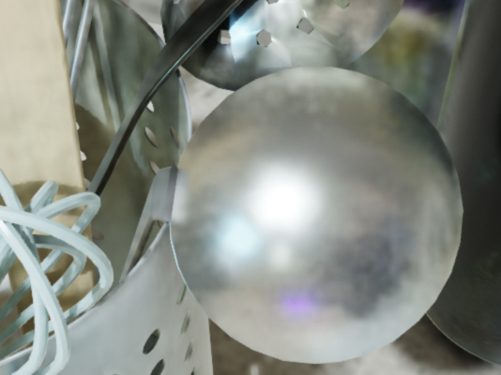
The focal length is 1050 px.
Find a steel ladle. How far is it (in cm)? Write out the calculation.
Position in the image: (300, 164)
Endpoints: (243, 344), (374, 78)
Size in the image = sqrt((374 - 243)^2 + (344 - 78)^2) = 297 px
Real size: about 5.8 cm
Distance = focal length * real size / size in the image = 1050 * 5.8 / 297 = 20.5 cm
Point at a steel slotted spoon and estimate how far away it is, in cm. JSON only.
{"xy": [339, 40], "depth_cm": 22.6}
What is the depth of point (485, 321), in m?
0.362
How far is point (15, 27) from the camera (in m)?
0.200
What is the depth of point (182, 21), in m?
0.240
